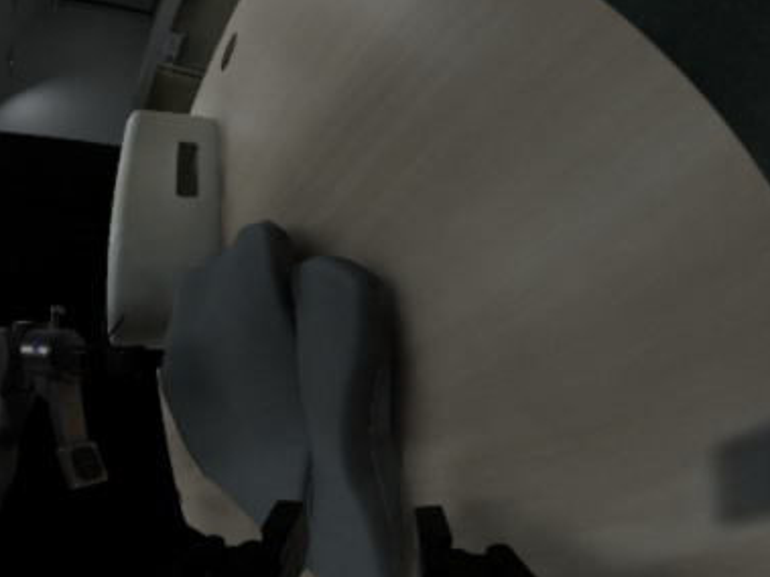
The side offset from the fingertips to the folded grey sweatpants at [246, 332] works out to 6 centimetres left.
In the eye-in-hand camera, the up/down gap between the gripper's aim and the folded grey sweatpants is 5 centimetres up.
Straight-line range from the fingertips to pixel [391, 254]: 9 centimetres.
